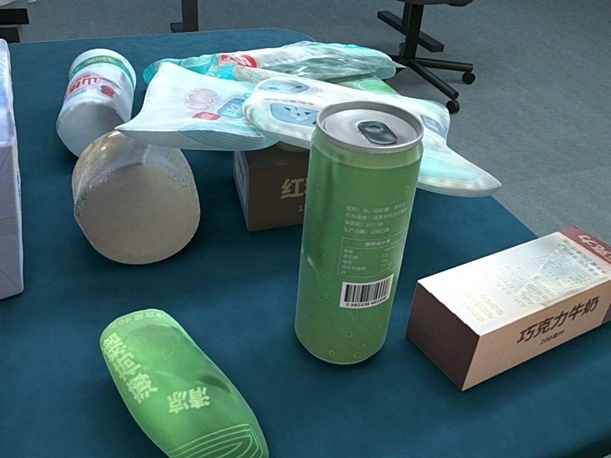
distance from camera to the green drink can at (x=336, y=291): 33.2 centimeters
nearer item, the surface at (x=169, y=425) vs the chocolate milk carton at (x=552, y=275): The surface at (x=169, y=425)
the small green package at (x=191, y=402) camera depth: 29.2 centimeters
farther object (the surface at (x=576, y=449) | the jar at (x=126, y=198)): The jar at (x=126, y=198)
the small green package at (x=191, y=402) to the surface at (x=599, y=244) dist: 28.5 centimeters
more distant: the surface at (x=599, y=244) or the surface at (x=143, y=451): The surface at (x=599, y=244)
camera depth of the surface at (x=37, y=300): 39.7 centimeters
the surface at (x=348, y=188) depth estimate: 29.6 centimeters
